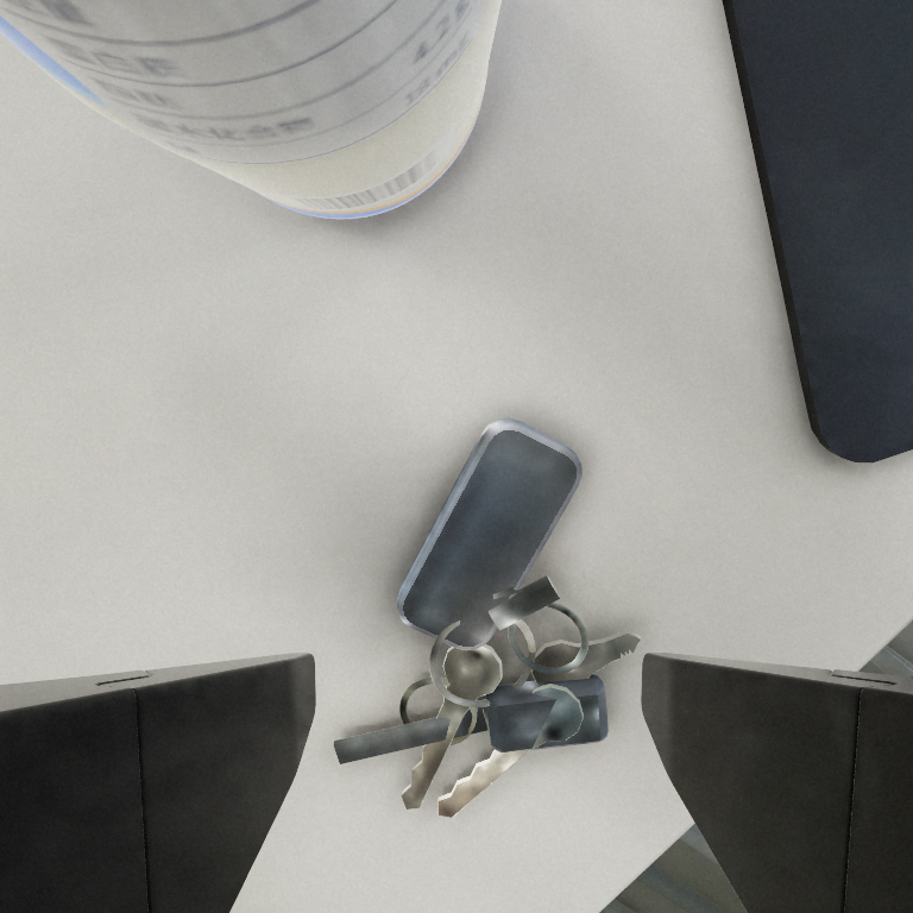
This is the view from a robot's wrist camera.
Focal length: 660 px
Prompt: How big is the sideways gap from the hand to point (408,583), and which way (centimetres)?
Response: For point (408,583): 1.7 centimetres left.

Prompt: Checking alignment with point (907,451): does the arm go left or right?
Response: For point (907,451), it's right.

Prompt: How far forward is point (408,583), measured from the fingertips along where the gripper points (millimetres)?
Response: Point (408,583): 72 millimetres.

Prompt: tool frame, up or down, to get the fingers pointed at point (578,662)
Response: In the tool frame, the vertical direction toward point (578,662) is down.

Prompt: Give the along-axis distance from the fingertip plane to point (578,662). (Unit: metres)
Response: Looks like 0.074 metres.

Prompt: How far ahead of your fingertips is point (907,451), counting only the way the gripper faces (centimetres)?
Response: About 7.4 centimetres.

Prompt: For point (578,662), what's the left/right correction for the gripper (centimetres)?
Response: Estimate: 3.1 centimetres right.

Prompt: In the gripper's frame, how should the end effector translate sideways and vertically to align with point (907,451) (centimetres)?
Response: It's 12.1 centimetres right and 3.0 centimetres up in the gripper's frame.

